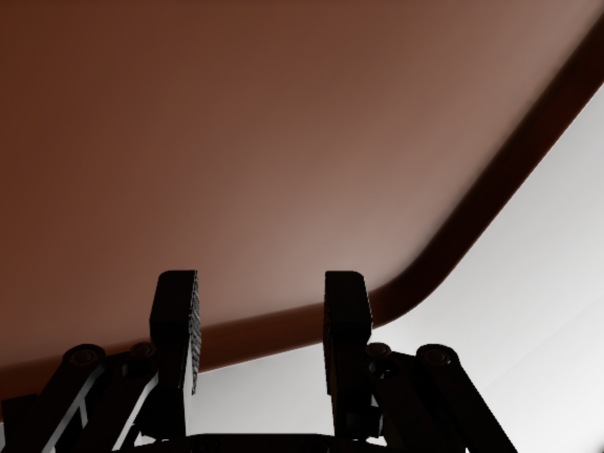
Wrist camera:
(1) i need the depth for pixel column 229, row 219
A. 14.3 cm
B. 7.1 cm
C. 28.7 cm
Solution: C
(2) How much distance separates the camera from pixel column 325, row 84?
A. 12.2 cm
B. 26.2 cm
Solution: B
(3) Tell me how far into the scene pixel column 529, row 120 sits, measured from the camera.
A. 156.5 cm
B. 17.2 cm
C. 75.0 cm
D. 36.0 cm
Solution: D
